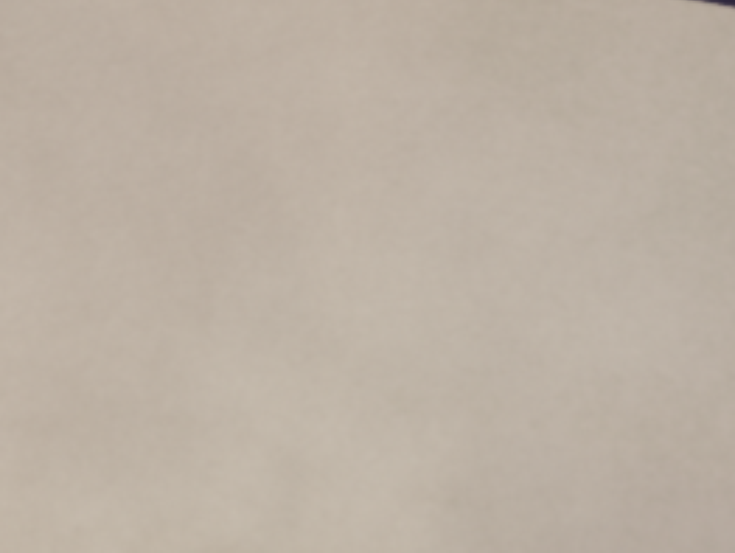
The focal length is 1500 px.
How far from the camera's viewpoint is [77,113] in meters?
0.317

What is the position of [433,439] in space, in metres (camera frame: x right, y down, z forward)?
(0.012, 0.030, 0.276)

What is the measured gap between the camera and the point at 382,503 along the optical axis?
27.2 cm

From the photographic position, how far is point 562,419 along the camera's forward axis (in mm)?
273

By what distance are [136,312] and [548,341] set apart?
0.080 metres

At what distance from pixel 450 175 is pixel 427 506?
0.068m

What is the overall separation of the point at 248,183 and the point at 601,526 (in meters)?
0.099

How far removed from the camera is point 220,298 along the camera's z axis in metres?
0.295

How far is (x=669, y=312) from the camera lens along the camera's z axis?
0.914 ft

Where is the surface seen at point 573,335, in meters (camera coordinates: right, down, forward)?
(0.039, 0.011, 0.280)

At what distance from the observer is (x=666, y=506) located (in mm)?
264

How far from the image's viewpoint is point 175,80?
1.041 feet

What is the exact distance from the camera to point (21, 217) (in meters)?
0.309

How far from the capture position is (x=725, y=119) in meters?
0.294

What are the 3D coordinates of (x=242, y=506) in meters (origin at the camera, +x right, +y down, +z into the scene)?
(-0.022, 0.042, 0.276)
